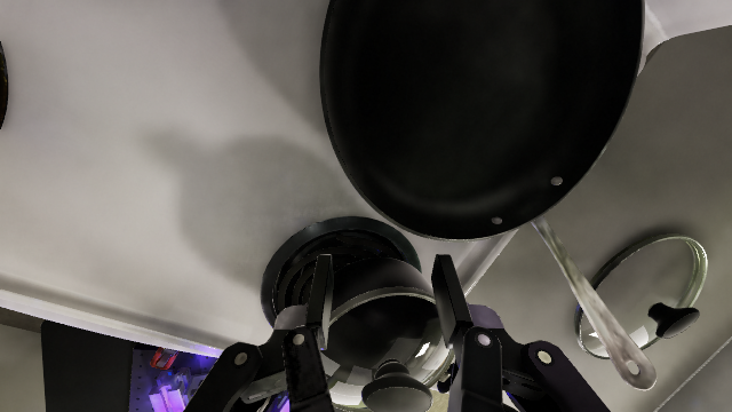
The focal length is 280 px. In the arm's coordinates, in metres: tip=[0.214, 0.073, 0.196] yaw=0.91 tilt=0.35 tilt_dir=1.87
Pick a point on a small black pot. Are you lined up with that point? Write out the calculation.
Small black pot: at (356, 282)
Spot straight below the gripper: (343, 182)
Offset right in the image ≈ 0.001 m
Offset up in the image ≈ -0.081 m
Image right, in the arm's axes = (cos(yaw), sin(yaw)) = (cos(0.91), sin(0.91)) = (0.614, 0.790)
Image up, in the arm's axes = (-sin(yaw), cos(yaw)) = (-0.790, 0.614)
Move = offset right × image right + offset up × image up = 0.001 × (0.614, 0.790) + (-0.081) × (-0.790, 0.614) = (0.065, -0.049) m
New position = tip + move = (0.214, 0.073) + (0.065, -0.049) = (0.279, 0.024) m
Distance to move = √(0.065² + (-0.049)²) = 0.081 m
Lined up (within 0.02 m)? 0.081 ≥ 0.02, so no
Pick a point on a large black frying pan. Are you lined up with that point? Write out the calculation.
Large black frying pan: at (467, 73)
Spot straight below the gripper: (343, 182)
Offset right in the image ≈ 0.113 m
Offset up in the image ≈ 0.101 m
Image right, in the arm's axes = (cos(yaw), sin(yaw)) = (cos(0.91), sin(0.91)) = (0.614, 0.790)
Image up, in the arm's axes = (-sin(yaw), cos(yaw)) = (-0.790, 0.614)
Move = offset right × image right + offset up × image up = 0.113 × (0.614, 0.790) + 0.101 × (-0.790, 0.614) = (-0.010, 0.151) m
New position = tip + move = (0.214, 0.073) + (-0.010, 0.151) = (0.204, 0.224) m
Distance to move = √((-0.010)² + 0.151²) = 0.151 m
Lined up (within 0.02 m)? 0.151 ≥ 0.02, so no
